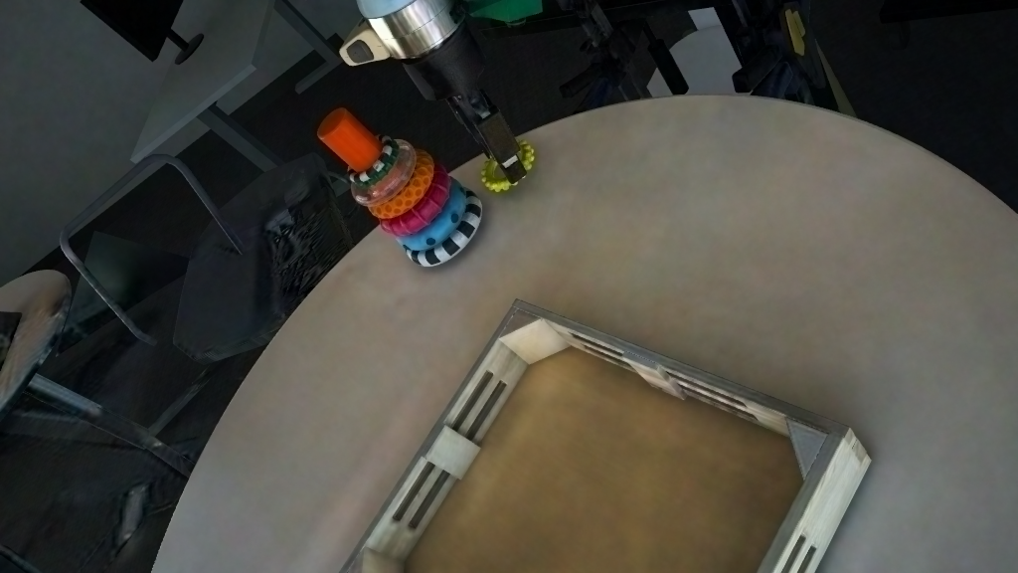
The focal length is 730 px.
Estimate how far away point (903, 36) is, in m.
1.943
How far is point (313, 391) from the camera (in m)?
0.839
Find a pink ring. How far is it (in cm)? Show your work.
Location: (428, 201)
Opposite edges: (391, 233), (448, 176)
Apparent size = sqrt((448 - 391)^2 + (233 - 176)^2) = 81 px
True size ≈ 8.7 cm
Distance = focal length * true size / apparent size = 730 * 8.7 / 81 = 78.4 cm
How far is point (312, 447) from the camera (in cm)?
78.5
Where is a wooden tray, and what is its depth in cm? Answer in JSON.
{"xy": [571, 399], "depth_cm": 61.1}
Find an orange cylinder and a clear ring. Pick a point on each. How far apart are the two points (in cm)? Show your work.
Orange cylinder: pixel (344, 127), depth ≈ 71.7 cm
Clear ring: pixel (396, 175), depth ≈ 74.5 cm
Gap across the image ≈ 6.3 cm
Depth gap = 74.5 - 71.7 = 2.8 cm
Total distance = sqrt(gap across the image^2 + depth gap^2) = sqrt(6.3^2 + 2.8^2) = 6.9 cm
